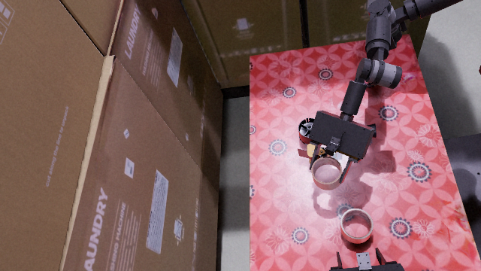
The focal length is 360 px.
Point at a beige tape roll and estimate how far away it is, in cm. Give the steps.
Location: (331, 162)
Endpoints: (326, 156), (326, 190)
Size in pixels = 190 - 156 = 34 px
Actual size ≈ 9.6 cm
Depth = focal length * actual size / size in pixels = 360 * 9.6 / 34 = 101.6 cm
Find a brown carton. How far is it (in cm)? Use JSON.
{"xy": [140, 214], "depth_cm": 100.8}
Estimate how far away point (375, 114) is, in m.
1.20
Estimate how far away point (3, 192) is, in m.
0.58
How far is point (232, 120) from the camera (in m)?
2.23
